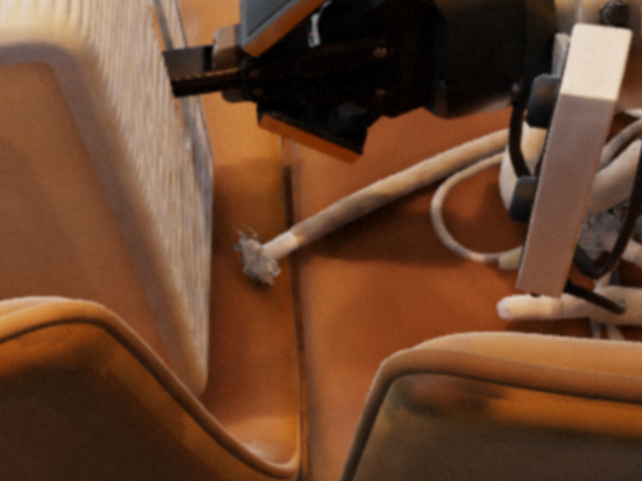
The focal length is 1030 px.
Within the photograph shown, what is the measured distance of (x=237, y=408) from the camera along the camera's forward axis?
1.731ft

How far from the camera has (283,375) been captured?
0.546 m

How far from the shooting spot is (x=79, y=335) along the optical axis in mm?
270

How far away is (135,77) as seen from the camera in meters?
0.407

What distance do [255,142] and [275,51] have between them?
0.166 meters

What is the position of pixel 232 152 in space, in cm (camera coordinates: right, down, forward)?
(-5.5, -5.3, 64.4)

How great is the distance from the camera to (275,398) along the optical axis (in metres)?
0.530

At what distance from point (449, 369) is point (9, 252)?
0.237 meters

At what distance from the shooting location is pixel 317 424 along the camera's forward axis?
0.530 metres

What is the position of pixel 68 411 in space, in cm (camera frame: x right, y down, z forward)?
(-7.4, 5.0, 29.6)

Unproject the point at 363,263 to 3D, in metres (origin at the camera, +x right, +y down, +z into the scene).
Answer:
(0.023, 0.014, 0.598)

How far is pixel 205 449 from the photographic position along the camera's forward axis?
357mm

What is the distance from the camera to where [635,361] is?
25.3 centimetres

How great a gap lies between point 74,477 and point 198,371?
0.597 ft

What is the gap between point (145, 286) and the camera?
449 millimetres
